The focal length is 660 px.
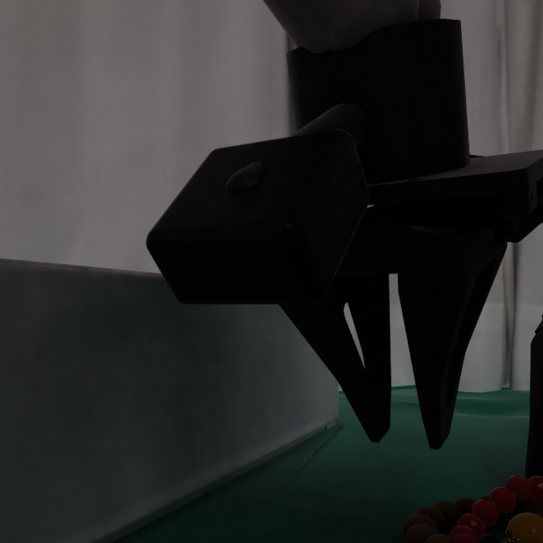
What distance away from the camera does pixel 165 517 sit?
0.264m

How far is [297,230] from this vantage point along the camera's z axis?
0.137 metres

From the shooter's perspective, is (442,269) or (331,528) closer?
(442,269)

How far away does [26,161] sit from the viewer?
2.763 feet

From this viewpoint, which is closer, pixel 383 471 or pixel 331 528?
pixel 331 528

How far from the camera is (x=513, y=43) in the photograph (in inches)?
29.51

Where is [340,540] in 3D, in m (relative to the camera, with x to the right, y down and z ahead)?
(0.026, 0.101, 0.243)

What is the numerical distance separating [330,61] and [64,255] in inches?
27.08

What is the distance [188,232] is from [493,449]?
341 millimetres

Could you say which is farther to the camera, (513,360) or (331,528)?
(513,360)

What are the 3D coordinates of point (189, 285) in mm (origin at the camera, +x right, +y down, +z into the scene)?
(-20, 4, 158)

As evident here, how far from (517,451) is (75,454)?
30.6 cm

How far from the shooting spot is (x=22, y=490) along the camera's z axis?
0.622ft

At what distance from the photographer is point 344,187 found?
15.6 cm

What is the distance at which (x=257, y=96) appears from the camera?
809 mm

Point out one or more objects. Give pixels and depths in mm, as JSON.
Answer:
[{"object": "red bead bracelet", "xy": [516, 539], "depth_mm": 218}]

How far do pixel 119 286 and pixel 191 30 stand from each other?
0.649m

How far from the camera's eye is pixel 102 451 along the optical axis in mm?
227
